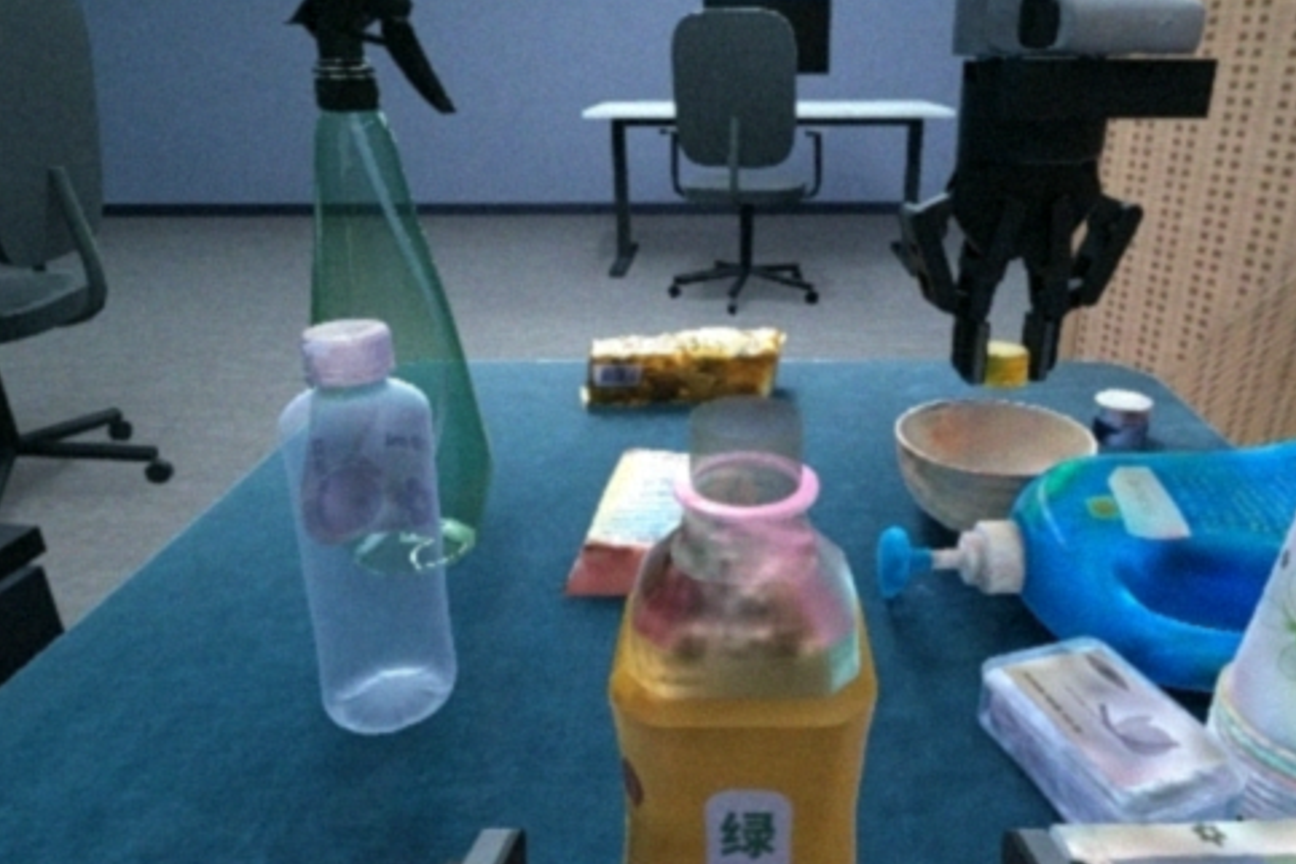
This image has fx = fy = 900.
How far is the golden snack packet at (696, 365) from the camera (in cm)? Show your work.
Physical span: about 15.2 cm
Edges: (588, 370), (777, 363)
Span in pixels = sqrt((777 - 588)^2 + (370 - 363)^2) = 189 px
Depth = focal length * physical span / span in pixels = 900 * 15.2 / 189 = 72.4 cm
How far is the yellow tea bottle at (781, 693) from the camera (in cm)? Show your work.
Physical span: about 6.0 cm
Edges: (609, 693), (876, 693)
Span in pixels = 876 - 609 = 267 px
Depth = focal length * physical span / span in pixels = 900 * 6.0 / 267 = 20.2 cm
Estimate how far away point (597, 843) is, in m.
0.333
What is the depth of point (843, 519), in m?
0.563
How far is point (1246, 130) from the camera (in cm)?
101.2
